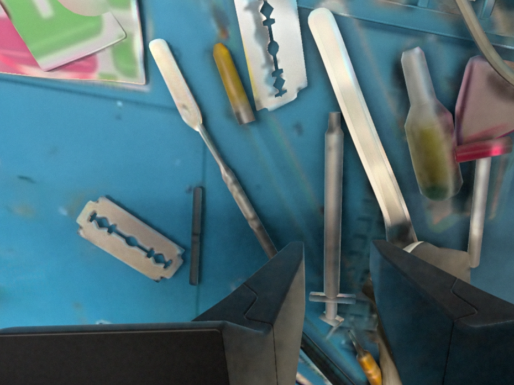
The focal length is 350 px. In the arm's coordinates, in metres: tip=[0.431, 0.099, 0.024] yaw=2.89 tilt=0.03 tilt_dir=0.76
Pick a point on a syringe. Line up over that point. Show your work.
Syringe: pixel (329, 270)
Where the gripper would land: (332, 222)
Offset right in the image ≈ -0.001 m
Offset up in the image ≈ -0.022 m
Image right, in the arm's axes = (cos(yaw), sin(yaw)) = (cos(2.89), sin(2.89)) = (-0.969, 0.249)
Image up, in the arm's axes = (-sin(yaw), cos(yaw)) = (-0.249, -0.969)
Move = offset right · image right + offset up · image up = -0.001 · (-0.969, 0.249) + (-0.022) · (-0.249, -0.969) = (0.006, 0.021) m
Target = tip + move = (0.431, 0.099) + (0.006, 0.021) = (0.437, 0.120) m
Length of the move = √(0.006² + 0.021²) = 0.022 m
Lined up already (within 0.02 m)? 0.022 ≥ 0.02, so no
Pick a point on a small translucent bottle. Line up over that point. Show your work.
Small translucent bottle: pixel (432, 141)
Where the gripper would land: (332, 222)
Offset right in the image ≈ 0.033 m
Offset up in the image ≈ 0.032 m
Image right, in the arm's axes = (cos(yaw), sin(yaw)) = (cos(2.89), sin(2.89)) = (-0.969, 0.249)
Image up, in the arm's axes = (-sin(yaw), cos(yaw)) = (-0.249, -0.969)
Move = offset right · image right + offset up · image up = 0.033 · (-0.969, 0.249) + 0.032 · (-0.249, -0.969) = (-0.040, -0.023) m
Target = tip + move = (0.431, 0.099) + (-0.040, -0.023) = (0.391, 0.076) m
Length of the move = √((-0.040)² + (-0.023)²) = 0.046 m
Lined up already (within 0.02 m)? 0.046 ≥ 0.02, so no
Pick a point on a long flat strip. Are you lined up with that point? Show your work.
Long flat strip: pixel (362, 140)
Where the gripper would land: (332, 222)
Offset right in the image ≈ 0.010 m
Offset up in the image ≈ 0.032 m
Image right, in the arm's axes = (cos(yaw), sin(yaw)) = (cos(2.89), sin(2.89)) = (-0.969, 0.249)
Image up, in the arm's axes = (-sin(yaw), cos(yaw)) = (-0.249, -0.969)
Move = offset right · image right + offset up · image up = 0.010 · (-0.969, 0.249) + 0.032 · (-0.249, -0.969) = (-0.018, -0.029) m
Target = tip + move = (0.431, 0.099) + (-0.018, -0.029) = (0.413, 0.070) m
Length of the move = √((-0.018)² + (-0.029)²) = 0.034 m
Lined up (within 0.02 m)? 0.034 ≥ 0.02, so no
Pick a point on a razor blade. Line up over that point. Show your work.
Razor blade: pixel (130, 223)
Where the gripper would land: (332, 222)
Offset right in the image ≈ -0.080 m
Offset up in the image ≈ -0.001 m
Image right, in the arm's axes = (cos(yaw), sin(yaw)) = (cos(2.89), sin(2.89)) = (-0.969, 0.249)
Image up, in the arm's axes = (-sin(yaw), cos(yaw)) = (-0.249, -0.969)
Move = offset right · image right + offset up · image up = -0.080 · (-0.969, 0.249) + (-0.001) · (-0.249, -0.969) = (0.078, -0.019) m
Target = tip + move = (0.431, 0.099) + (0.078, -0.019) = (0.509, 0.080) m
Length of the move = √(0.078² + (-0.019)²) = 0.080 m
Lined up already (within 0.02 m)? 0.080 ≥ 0.02, so no
